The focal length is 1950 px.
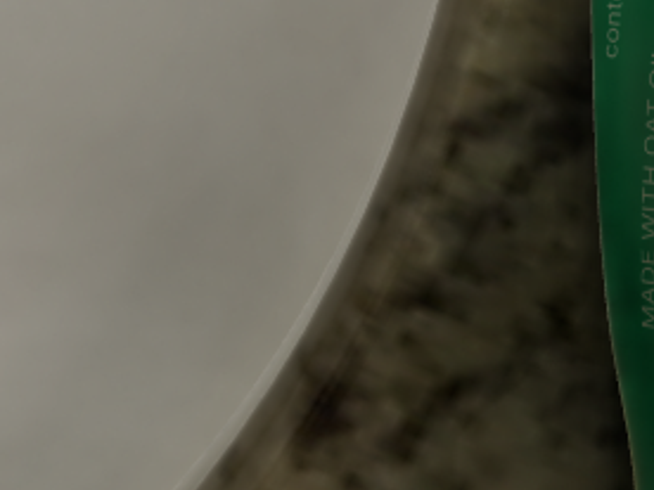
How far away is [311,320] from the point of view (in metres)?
0.193

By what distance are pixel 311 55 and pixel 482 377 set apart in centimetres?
7.8

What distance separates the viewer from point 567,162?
7.19 inches

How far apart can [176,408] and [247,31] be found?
0.054m

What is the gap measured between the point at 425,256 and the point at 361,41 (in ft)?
0.218

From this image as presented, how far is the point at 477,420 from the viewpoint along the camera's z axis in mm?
190

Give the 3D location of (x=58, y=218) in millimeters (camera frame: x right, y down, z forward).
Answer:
(-38, -4, 278)

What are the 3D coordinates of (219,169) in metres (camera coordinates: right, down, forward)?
(-0.014, -0.010, 0.263)

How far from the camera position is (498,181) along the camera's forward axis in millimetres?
183

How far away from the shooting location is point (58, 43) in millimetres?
287

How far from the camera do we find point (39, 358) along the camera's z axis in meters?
0.270

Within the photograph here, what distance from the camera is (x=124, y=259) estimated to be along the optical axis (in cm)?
26.8

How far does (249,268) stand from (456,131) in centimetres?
7.2

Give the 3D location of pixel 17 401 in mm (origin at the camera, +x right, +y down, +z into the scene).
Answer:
(-42, 21, 268)

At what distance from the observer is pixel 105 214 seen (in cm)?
27.4

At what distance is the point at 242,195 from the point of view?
257mm
